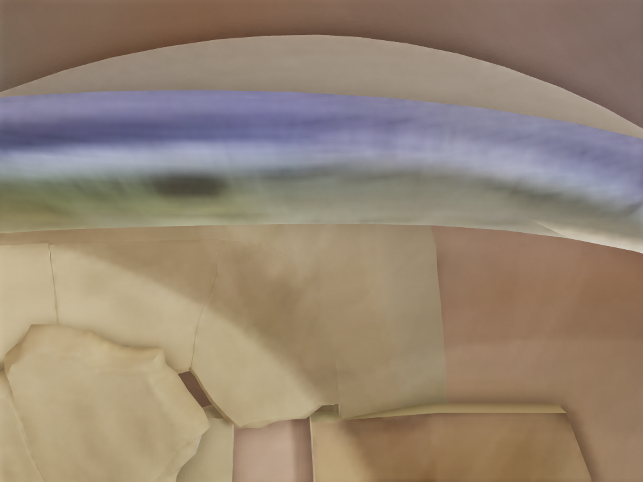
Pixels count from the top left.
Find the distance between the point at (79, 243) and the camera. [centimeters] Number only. 9.5
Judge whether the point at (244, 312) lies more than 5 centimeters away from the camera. yes
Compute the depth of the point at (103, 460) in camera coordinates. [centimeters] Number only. 9.4
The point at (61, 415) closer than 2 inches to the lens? no
